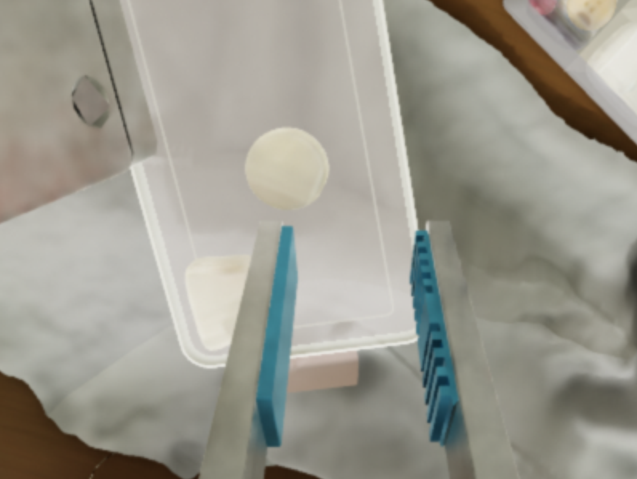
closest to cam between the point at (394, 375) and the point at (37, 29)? The point at (37, 29).
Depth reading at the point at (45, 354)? 28.6 centimetres.
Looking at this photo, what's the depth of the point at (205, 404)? 30.3 centimetres.
